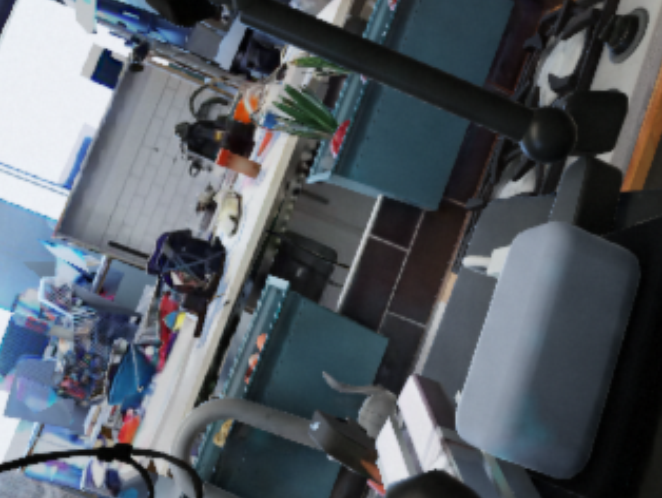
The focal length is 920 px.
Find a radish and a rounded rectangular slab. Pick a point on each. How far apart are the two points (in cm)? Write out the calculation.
Radish: pixel (300, 108), depth ≈ 92.5 cm
Rounded rectangular slab: pixel (511, 406), depth ≈ 32.4 cm
Gap in the image plane ≈ 20.7 cm
Depth gap = 92.5 - 32.4 = 60.1 cm
Distance = √(gap in the image plane² + depth gap²) = √(20.7² + 60.1²) = 63.6 cm
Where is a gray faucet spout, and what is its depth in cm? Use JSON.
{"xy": [232, 408], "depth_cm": 82.5}
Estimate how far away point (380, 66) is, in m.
0.403
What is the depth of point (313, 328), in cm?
88.6
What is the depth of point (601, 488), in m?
0.322
